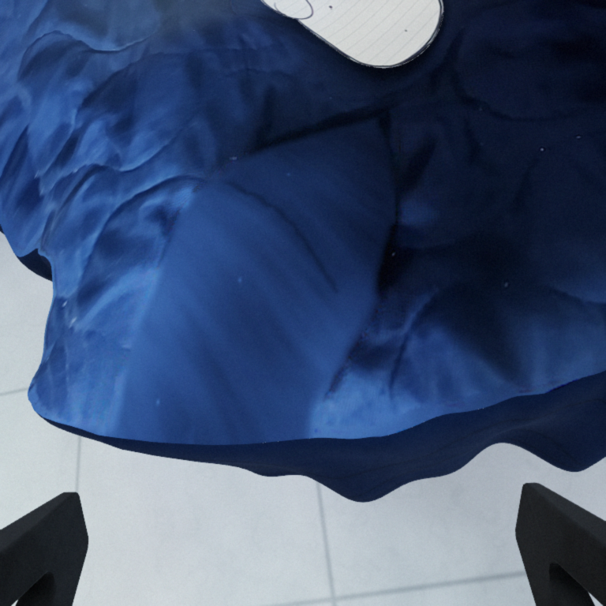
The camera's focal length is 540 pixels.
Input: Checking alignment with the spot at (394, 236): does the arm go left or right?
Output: right
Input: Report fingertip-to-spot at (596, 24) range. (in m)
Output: about 0.30 metres
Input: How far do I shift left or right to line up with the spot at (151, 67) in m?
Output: 0.09 metres left
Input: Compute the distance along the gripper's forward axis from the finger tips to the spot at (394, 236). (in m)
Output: about 0.16 metres
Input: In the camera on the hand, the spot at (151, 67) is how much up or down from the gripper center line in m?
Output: 0.09 metres up
